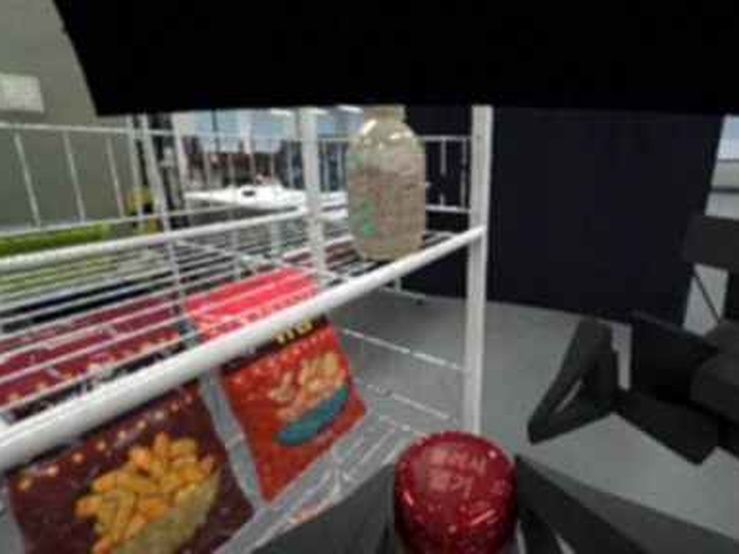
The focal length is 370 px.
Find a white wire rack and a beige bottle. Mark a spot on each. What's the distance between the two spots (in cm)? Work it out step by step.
White wire rack: pixel (83, 414), depth ≈ 10.8 cm
Beige bottle: pixel (399, 210), depth ≈ 26.9 cm
Gap across the image ≈ 11.2 cm
Depth gap = 26.9 - 10.8 = 16.1 cm
Total distance = sqrt(gap across the image^2 + depth gap^2) = sqrt(11.2^2 + 16.1^2) = 19.6 cm
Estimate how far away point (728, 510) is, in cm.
100.6
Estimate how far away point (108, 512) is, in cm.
26.8
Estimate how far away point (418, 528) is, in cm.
9.4
